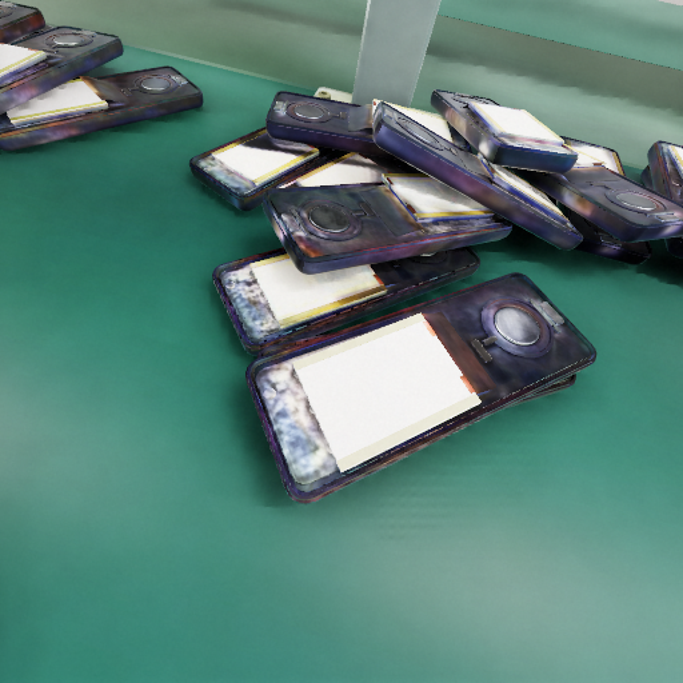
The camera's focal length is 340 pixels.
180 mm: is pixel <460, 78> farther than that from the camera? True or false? True
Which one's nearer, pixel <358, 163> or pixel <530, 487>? pixel <530, 487>
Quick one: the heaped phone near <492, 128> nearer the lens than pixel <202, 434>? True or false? False
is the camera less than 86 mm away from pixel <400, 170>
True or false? False
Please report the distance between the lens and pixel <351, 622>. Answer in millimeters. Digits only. 94
